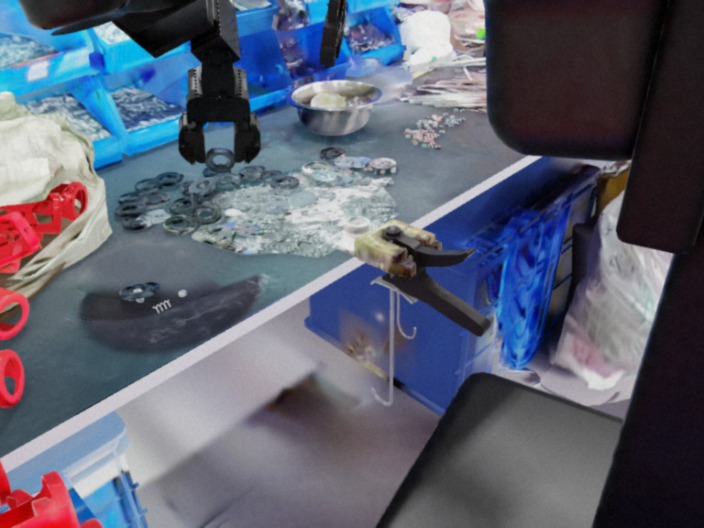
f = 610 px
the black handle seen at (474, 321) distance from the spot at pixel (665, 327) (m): 0.280
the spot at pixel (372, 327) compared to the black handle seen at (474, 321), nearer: black handle seen at (474, 321)
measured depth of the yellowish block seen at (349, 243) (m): 0.818
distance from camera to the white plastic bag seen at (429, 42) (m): 1.517
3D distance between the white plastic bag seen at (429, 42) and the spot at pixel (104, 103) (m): 0.826
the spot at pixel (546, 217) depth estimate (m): 1.240
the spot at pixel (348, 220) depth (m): 0.839
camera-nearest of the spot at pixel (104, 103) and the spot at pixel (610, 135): spot at pixel (610, 135)
